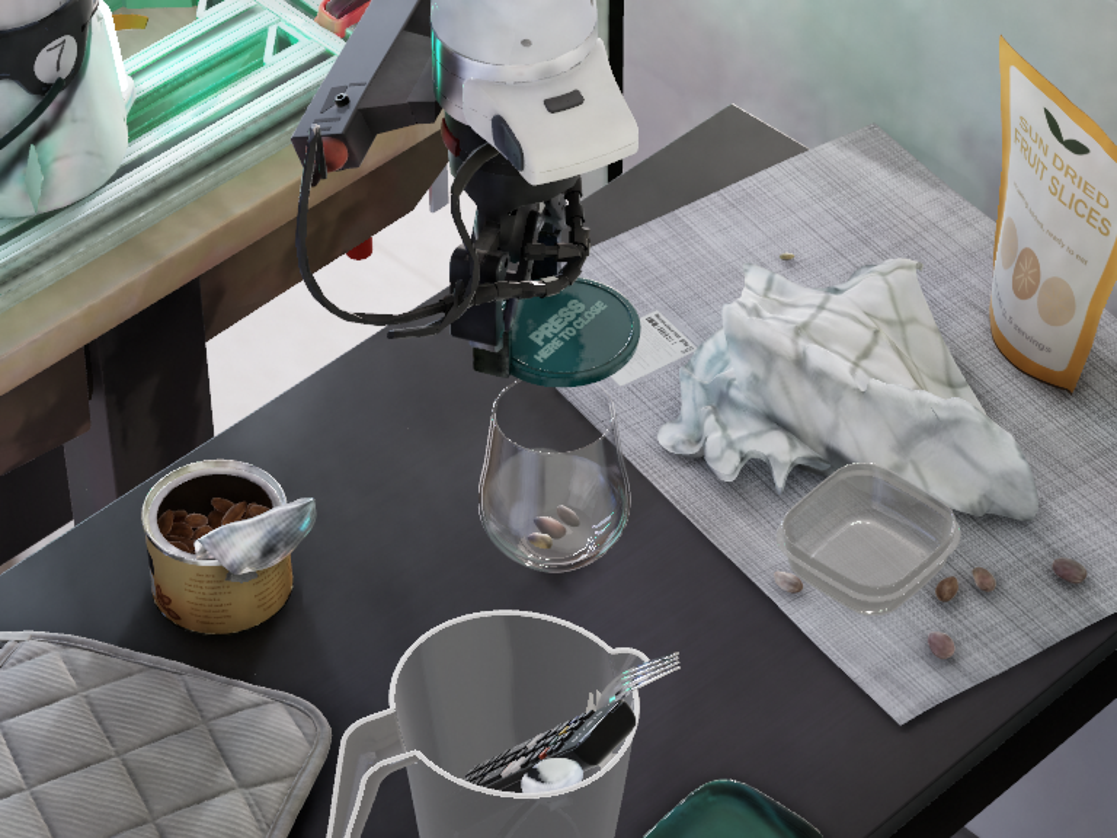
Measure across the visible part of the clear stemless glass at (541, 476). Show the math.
True span ≈ 8.6 cm
Edge pixels: (481, 474), (628, 480)
Span in the image = √((628 − 481)² + (480 − 474)²) = 147 px
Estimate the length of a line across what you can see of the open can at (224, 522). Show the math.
True span ≈ 10.5 cm
Edge pixels: (189, 632), (245, 462)
Span in the image = √((245 − 189)² + (632 − 462)²) = 179 px
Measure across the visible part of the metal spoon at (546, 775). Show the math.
True span ≈ 3.2 cm
Edge pixels: (522, 780), (581, 768)
Span in the image = √((581 − 522)² + (780 − 768)²) = 60 px
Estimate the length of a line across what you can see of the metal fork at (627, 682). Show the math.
True span ≈ 5.0 cm
Edge pixels: (599, 698), (677, 656)
Span in the image = √((677 − 599)² + (698 − 656)²) = 89 px
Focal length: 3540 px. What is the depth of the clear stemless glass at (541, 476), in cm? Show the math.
Distance from the camera = focal length × true span / span in the image = 3540 × 8.6 / 147 = 207.1 cm
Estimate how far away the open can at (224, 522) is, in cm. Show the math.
Distance from the camera = focal length × true span / span in the image = 3540 × 10.5 / 179 = 207.7 cm
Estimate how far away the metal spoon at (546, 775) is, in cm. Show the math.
Distance from the camera = focal length × true span / span in the image = 3540 × 3.2 / 60 = 188.8 cm
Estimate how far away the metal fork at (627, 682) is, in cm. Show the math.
Distance from the camera = focal length × true span / span in the image = 3540 × 5.0 / 89 = 198.9 cm
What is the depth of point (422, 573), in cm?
210.7
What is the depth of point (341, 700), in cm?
203.4
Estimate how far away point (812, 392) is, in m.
2.136
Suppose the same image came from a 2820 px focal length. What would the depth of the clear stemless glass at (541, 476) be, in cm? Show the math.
Distance from the camera = focal length × true span / span in the image = 2820 × 8.6 / 147 = 165.0 cm
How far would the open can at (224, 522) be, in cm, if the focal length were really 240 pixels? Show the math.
Distance from the camera = focal length × true span / span in the image = 240 × 10.5 / 179 = 14.1 cm
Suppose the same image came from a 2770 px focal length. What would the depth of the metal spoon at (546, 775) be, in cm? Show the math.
Distance from the camera = focal length × true span / span in the image = 2770 × 3.2 / 60 = 147.7 cm
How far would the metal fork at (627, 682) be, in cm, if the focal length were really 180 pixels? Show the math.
Distance from the camera = focal length × true span / span in the image = 180 × 5.0 / 89 = 10.1 cm
